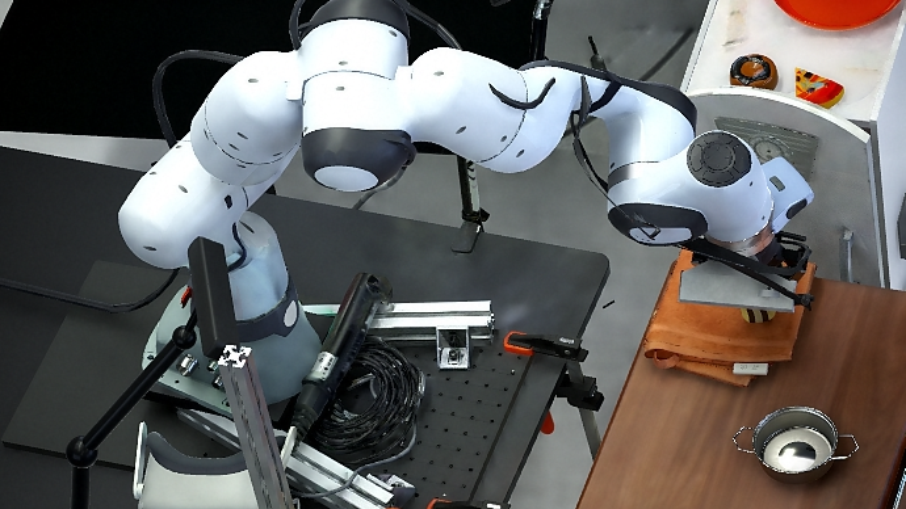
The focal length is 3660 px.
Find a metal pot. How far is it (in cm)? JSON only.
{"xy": [801, 441], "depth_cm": 428.0}
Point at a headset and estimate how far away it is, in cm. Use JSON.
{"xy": [170, 501], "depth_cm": 426.8}
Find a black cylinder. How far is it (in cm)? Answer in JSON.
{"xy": [336, 341], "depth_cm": 444.6}
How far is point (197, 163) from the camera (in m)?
4.17
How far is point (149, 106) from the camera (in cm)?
488.4
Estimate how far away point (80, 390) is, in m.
4.57
